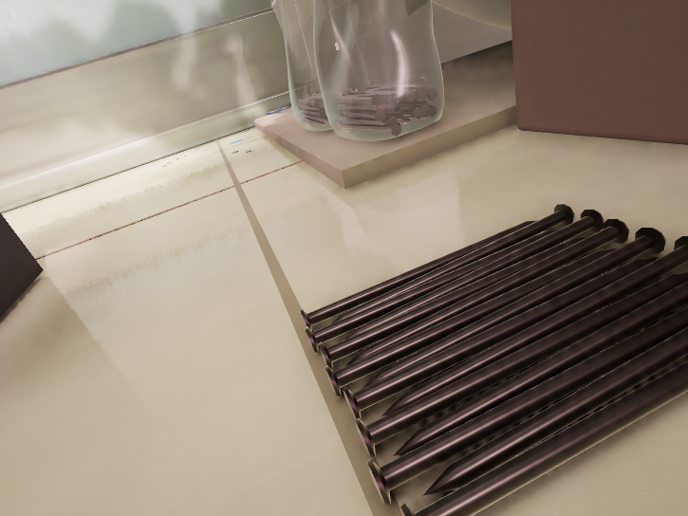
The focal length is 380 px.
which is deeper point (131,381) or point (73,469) point (131,381)
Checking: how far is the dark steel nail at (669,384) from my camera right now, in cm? 5.7
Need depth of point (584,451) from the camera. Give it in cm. 5.3
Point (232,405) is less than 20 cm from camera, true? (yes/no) yes
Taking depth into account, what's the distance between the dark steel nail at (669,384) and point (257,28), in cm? 63.6
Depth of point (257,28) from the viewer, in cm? 55.4
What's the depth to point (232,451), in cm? 7.1
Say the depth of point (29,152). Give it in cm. 51.8
